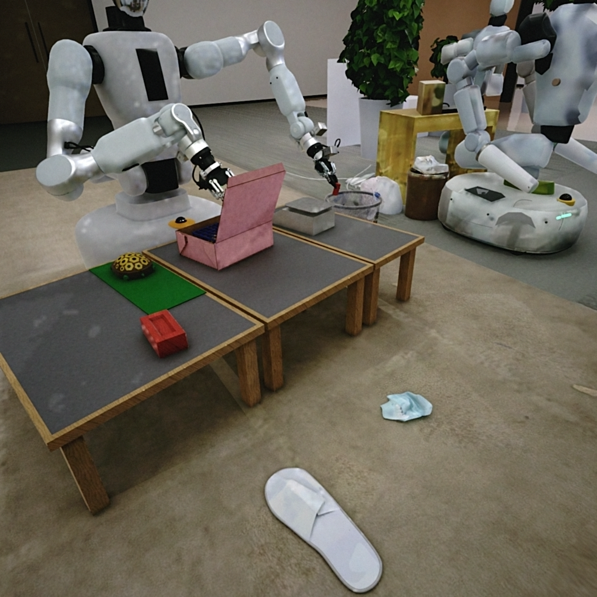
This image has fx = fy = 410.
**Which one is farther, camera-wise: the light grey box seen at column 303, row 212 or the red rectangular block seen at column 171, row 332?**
light grey box

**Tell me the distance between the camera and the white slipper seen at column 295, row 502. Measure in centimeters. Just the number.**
81.5

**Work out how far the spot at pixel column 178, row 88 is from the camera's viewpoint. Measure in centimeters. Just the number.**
136.8

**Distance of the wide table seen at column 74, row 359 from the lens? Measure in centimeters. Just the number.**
85.9

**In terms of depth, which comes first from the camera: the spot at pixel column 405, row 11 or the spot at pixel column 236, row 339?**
spot at pixel column 236, row 339

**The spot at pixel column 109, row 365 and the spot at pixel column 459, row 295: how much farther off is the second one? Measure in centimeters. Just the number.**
67.7

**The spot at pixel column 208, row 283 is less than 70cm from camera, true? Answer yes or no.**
No.

